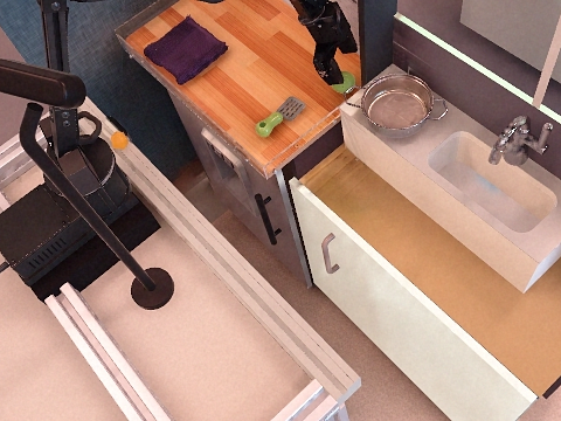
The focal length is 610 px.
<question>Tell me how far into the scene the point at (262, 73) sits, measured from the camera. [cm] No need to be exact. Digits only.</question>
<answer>97</answer>
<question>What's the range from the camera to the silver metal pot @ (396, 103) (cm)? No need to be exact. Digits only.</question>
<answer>87</answer>
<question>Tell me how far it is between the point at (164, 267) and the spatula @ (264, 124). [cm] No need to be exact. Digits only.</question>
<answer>25</answer>
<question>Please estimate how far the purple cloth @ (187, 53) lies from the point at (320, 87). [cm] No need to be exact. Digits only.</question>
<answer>23</answer>
